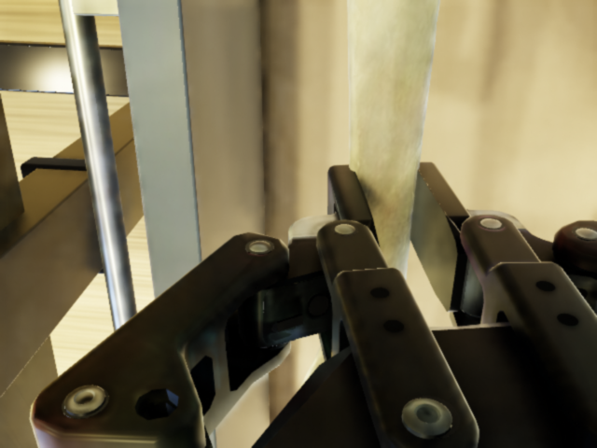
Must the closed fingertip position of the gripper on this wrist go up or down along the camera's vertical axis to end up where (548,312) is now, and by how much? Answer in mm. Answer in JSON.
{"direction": "down", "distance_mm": 22}

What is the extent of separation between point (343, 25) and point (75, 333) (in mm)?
1268

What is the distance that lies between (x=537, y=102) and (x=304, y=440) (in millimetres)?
305

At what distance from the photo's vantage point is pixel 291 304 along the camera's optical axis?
12.2cm

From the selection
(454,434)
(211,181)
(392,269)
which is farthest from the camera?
(211,181)

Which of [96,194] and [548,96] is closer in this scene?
[96,194]

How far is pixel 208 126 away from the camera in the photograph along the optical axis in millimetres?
245

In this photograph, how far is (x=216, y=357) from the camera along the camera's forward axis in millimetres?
107

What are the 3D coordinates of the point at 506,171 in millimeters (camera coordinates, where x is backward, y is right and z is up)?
(-355, 125, 32)

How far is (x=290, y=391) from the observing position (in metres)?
0.456

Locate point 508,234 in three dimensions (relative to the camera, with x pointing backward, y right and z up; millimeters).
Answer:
(-123, 44, -2)

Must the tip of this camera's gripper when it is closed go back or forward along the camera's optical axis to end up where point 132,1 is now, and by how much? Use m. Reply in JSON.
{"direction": "forward", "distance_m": 0.031}

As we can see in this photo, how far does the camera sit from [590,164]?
0.347 m

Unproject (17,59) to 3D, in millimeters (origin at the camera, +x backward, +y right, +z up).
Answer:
(-1020, -483, 283)

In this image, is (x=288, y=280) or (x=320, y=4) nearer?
(x=288, y=280)

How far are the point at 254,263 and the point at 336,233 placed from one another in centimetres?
2.0

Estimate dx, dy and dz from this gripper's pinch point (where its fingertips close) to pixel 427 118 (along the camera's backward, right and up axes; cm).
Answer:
(-17.5, 5.2, 5.3)

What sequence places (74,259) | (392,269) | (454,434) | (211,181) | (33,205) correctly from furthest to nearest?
(74,259) → (33,205) → (211,181) → (392,269) → (454,434)

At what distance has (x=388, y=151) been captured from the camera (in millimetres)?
156

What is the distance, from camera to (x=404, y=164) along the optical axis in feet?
0.518

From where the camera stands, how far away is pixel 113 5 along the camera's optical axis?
22.7 centimetres

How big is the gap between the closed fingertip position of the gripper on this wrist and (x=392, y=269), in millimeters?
70

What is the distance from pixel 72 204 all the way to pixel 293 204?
0.174 m

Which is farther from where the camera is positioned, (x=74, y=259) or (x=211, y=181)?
(x=74, y=259)

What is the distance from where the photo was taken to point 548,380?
8.4 centimetres

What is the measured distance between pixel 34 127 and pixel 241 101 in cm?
101.4
